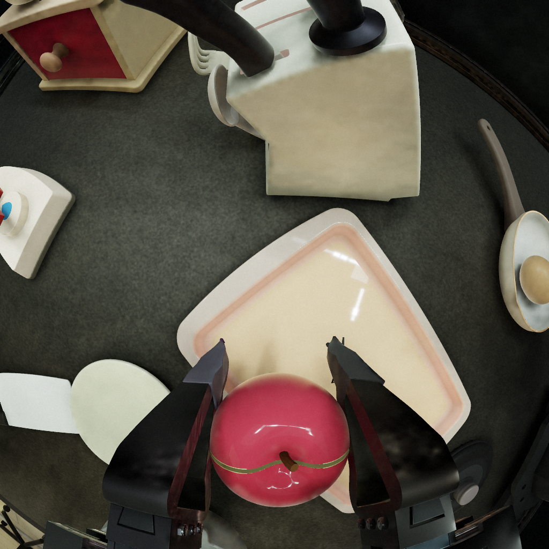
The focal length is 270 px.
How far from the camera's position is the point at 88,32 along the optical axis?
4.23 inches

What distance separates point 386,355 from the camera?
0.596ft

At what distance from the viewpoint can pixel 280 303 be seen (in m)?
0.177

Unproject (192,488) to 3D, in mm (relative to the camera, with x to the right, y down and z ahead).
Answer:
(-32, 83, 79)

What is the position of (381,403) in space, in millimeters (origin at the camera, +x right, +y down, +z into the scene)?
(36, 44, 80)

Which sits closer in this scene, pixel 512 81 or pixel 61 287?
pixel 61 287

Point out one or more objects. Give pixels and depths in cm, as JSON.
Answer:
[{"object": "toy sharpening steel", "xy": [346, 23], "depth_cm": 4.9}]

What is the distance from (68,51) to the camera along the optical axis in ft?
0.404

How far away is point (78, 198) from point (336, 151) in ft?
0.633

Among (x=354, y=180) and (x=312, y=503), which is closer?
(x=354, y=180)

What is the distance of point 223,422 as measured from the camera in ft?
0.286

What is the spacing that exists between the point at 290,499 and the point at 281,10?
0.188 meters

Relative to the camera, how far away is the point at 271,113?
89mm

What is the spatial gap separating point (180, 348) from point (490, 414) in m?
0.303

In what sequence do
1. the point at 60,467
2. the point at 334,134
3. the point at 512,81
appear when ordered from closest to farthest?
1. the point at 334,134
2. the point at 60,467
3. the point at 512,81

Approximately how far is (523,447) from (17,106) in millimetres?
758

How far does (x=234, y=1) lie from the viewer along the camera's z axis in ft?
0.636

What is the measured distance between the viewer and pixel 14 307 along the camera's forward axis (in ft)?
0.524
